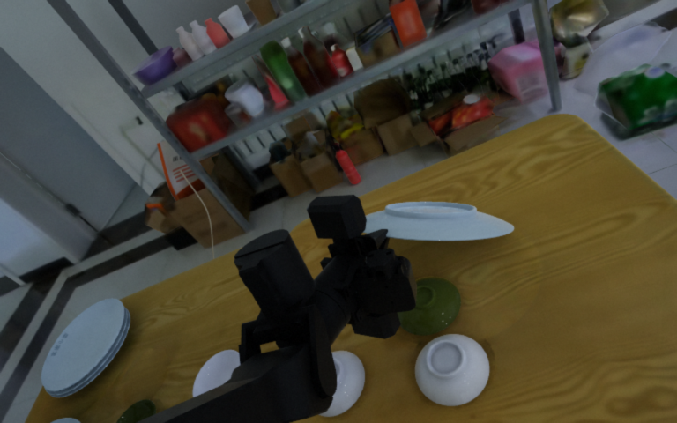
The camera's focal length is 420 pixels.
1. Please estimate how far the green package @ x=658, y=99 lies from the surface at x=69, y=350. Reply in plain English.
It's about 197.3 centimetres.
2. From this vantage point, how far off is the green package @ x=658, y=99? Reply in plain English.
152.9 centimetres from the camera.
3. Distance of the surface at x=286, y=285 from the lens? Reply in plain English.
Estimated at 37.9 centimetres.
